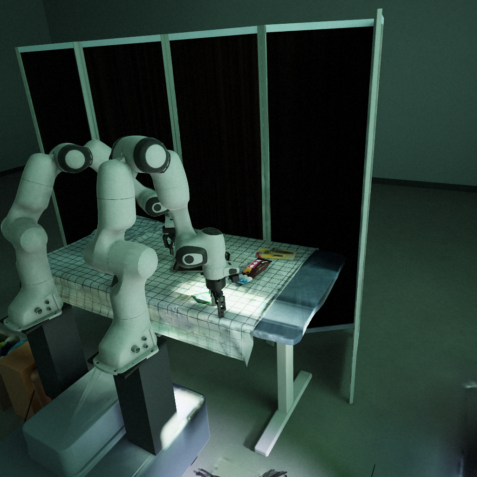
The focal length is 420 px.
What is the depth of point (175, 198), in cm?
133.3
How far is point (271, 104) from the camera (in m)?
1.97
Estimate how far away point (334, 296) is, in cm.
244.1
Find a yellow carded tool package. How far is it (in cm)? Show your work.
Position in the image: (289, 254)
Opposite edges: (258, 250), (295, 254)
Apparent size = √((295 - 258)² + (254 - 250)²) = 37 px
Real size ≈ 18.8 cm
Depth = focal length × real size / apparent size = 420 × 18.8 / 37 = 213.4 cm
